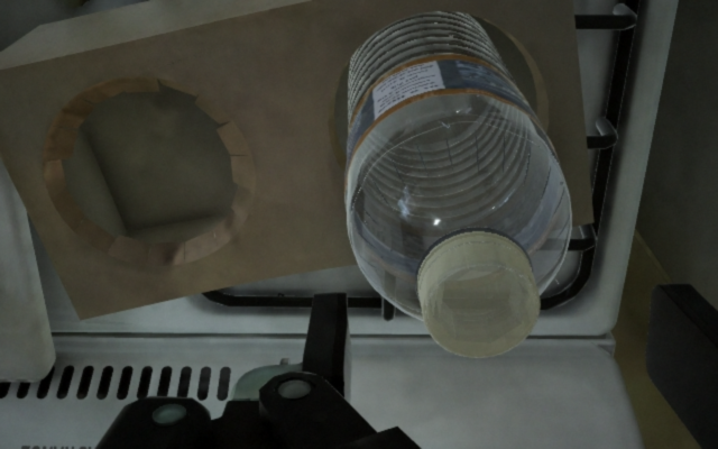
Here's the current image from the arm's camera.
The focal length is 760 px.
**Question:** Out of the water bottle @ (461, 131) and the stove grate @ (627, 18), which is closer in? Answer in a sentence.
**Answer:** Of the water bottle @ (461, 131) and the stove grate @ (627, 18), the shallower in depth is the water bottle.

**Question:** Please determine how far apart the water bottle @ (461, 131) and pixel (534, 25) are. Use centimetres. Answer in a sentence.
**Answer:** The real-world distance between the water bottle @ (461, 131) and pixel (534, 25) is approximately 9.2 centimetres.

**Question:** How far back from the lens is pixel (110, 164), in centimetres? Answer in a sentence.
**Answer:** Measured from the camera, pixel (110, 164) is 36.8 centimetres away.

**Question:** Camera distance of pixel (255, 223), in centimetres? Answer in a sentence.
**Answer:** In camera coordinates, pixel (255, 223) has a depth of 30.7 centimetres.

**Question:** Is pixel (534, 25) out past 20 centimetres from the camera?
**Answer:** Yes

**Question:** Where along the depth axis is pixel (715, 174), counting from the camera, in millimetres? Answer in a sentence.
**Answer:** In camera coordinates, pixel (715, 174) has a depth of 433 millimetres.

